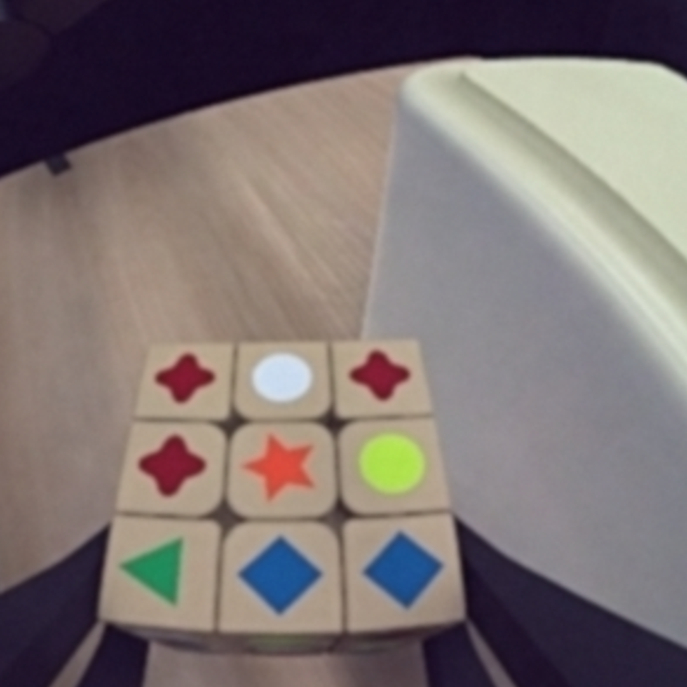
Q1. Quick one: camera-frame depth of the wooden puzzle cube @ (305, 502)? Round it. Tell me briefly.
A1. Looks like 8cm.

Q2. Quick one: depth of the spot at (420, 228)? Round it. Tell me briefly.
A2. Looks like 15cm.

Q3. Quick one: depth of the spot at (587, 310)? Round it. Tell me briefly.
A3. Looks like 9cm.

